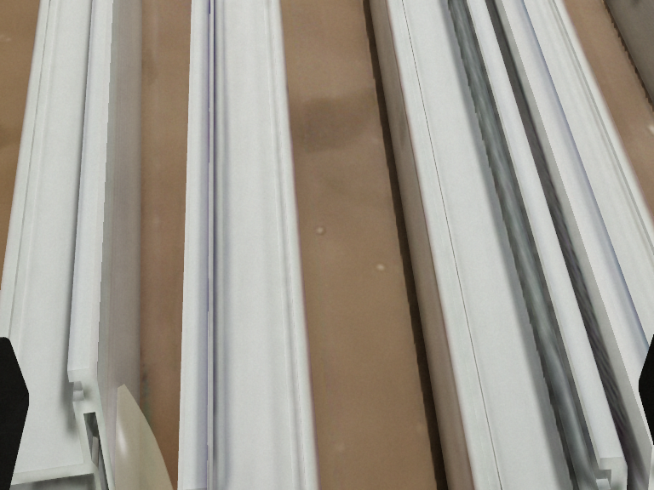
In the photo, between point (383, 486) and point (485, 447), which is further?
point (383, 486)

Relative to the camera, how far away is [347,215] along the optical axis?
0.907 feet

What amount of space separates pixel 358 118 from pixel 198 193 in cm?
11.3

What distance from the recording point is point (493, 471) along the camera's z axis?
0.619ft

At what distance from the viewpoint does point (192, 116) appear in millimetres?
231

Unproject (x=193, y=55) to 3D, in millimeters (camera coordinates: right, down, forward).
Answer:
(-47, -66, 248)

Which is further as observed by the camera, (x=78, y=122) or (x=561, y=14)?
(x=561, y=14)

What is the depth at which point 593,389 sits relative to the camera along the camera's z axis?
0.596 feet

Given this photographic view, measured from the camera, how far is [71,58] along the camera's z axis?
0.274 m

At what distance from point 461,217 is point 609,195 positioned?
0.170 feet

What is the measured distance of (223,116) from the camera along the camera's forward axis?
25.6 centimetres

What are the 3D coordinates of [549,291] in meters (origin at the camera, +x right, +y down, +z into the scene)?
(0.063, 0.013, 0.200)

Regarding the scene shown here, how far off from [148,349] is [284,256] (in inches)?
2.39

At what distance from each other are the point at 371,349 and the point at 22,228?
0.402 feet

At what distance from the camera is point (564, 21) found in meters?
0.289

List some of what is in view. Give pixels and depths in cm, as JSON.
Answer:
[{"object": "white profile", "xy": [515, 314], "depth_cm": 21.4}]

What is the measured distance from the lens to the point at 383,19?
1.003ft

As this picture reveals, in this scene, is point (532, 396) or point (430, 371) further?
point (430, 371)
